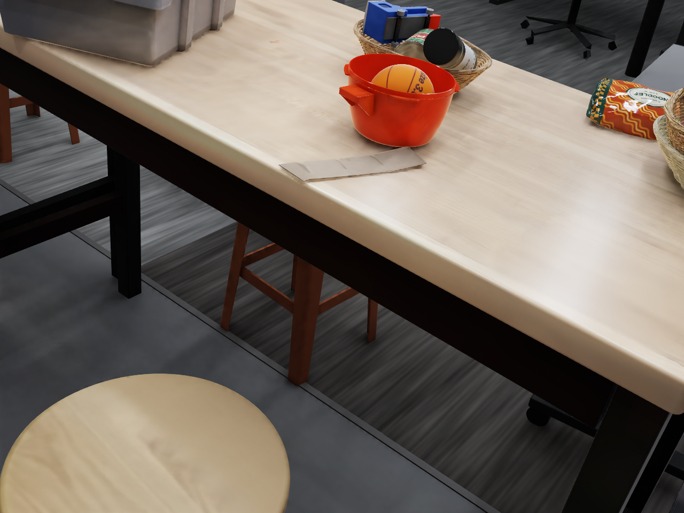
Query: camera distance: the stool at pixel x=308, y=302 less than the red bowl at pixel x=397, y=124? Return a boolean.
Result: False
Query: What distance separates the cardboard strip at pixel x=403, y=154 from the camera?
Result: About 0.9 m.
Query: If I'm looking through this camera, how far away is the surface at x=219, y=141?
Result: About 0.9 m.
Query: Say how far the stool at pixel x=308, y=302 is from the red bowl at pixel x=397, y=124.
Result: About 1.0 m.
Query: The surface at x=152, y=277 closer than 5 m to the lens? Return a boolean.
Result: True
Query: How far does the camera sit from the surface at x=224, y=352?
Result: About 2.1 m.
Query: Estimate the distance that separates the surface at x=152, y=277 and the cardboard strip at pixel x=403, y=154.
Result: About 1.6 m.
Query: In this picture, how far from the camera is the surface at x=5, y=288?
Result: About 2.2 m.
